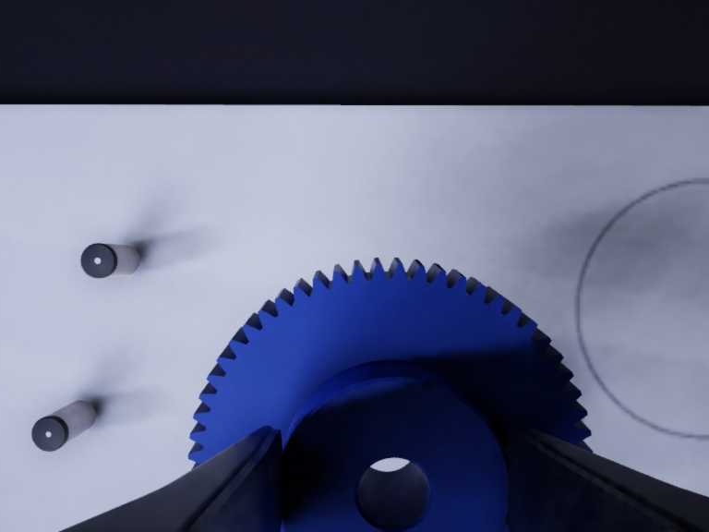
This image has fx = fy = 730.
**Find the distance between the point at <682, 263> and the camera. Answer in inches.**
7.0 inches.

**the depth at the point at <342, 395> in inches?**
3.9 inches.

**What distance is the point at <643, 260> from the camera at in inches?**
7.0 inches.

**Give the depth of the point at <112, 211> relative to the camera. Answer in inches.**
7.0 inches.

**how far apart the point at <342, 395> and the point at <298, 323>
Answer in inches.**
0.6 inches.

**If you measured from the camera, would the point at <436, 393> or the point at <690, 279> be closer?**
The point at <436, 393>.

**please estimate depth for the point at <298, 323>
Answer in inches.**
4.3 inches.

